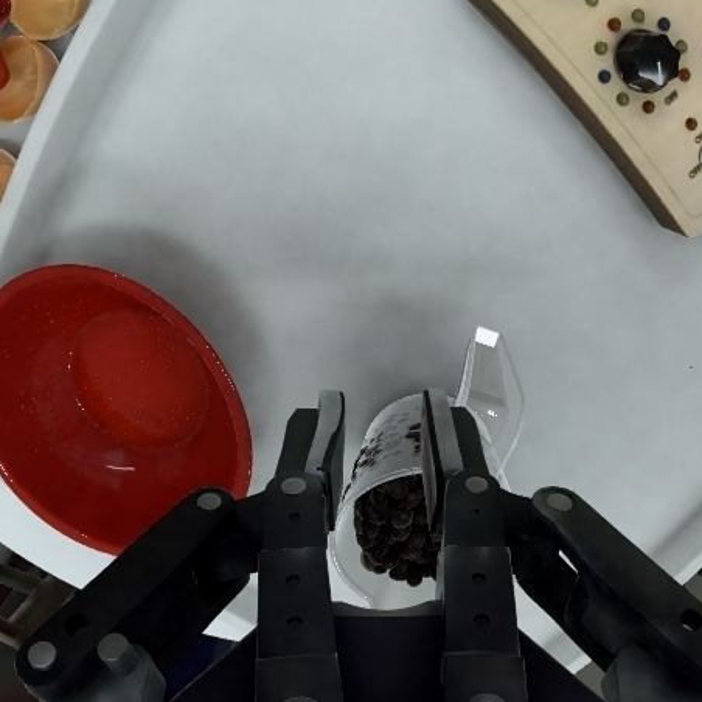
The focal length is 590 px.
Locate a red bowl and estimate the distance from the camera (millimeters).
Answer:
[42, 378], 309 millimeters

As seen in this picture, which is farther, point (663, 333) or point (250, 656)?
point (663, 333)

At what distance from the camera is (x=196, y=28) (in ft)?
0.801

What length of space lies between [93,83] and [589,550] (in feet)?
0.910

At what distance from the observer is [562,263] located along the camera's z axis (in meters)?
0.269

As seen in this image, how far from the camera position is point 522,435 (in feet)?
1.006

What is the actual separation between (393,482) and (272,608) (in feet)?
0.497

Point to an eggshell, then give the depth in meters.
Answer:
(53, 0), 0.241 meters

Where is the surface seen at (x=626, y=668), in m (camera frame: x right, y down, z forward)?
(0.048, 0.056, 0.086)

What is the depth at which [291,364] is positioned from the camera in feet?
0.998

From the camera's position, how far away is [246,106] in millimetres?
257

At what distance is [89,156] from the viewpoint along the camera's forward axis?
272 millimetres

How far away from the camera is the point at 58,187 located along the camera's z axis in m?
0.274

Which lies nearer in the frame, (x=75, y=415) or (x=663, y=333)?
(x=663, y=333)

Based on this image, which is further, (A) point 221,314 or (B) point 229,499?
(A) point 221,314

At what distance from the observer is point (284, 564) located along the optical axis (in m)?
0.099

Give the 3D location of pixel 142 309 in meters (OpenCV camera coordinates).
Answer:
(-0.110, -0.021, 0.297)

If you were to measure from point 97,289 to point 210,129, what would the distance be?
99 mm

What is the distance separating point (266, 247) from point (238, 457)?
3.97 inches
